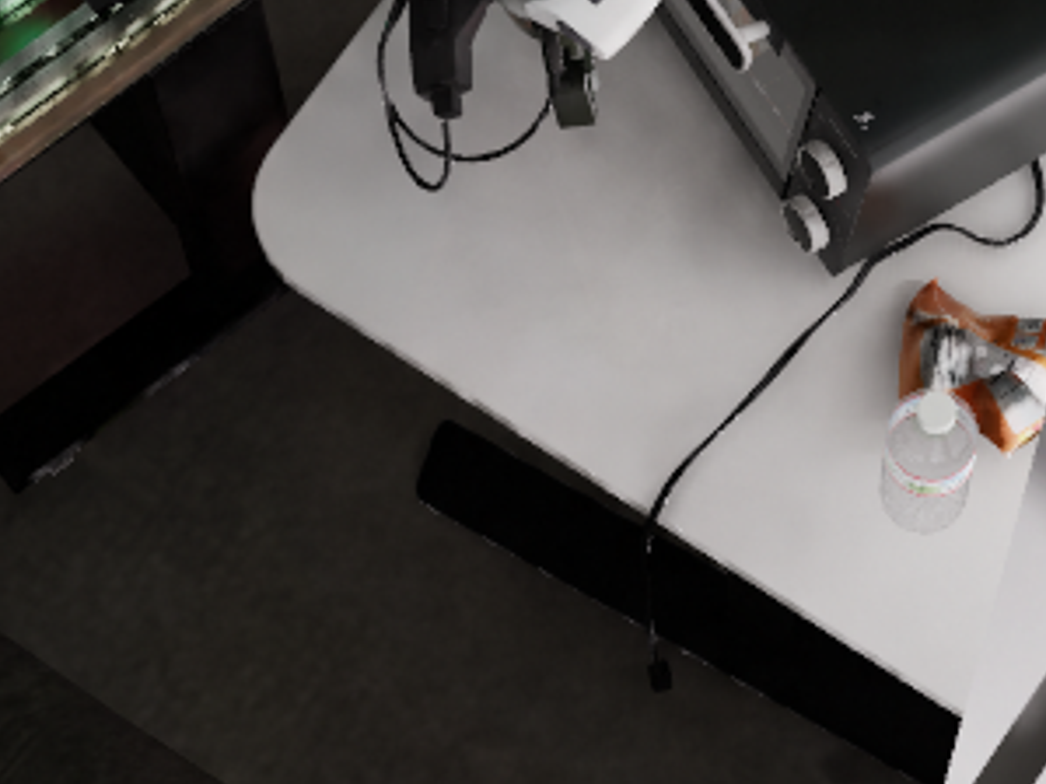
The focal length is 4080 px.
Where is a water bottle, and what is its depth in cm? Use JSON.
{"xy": [928, 467], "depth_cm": 278.1}
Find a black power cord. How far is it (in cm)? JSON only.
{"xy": [781, 362], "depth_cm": 292.5}
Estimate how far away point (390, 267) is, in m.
3.014
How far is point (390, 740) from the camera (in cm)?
365.9
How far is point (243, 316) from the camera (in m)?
3.698
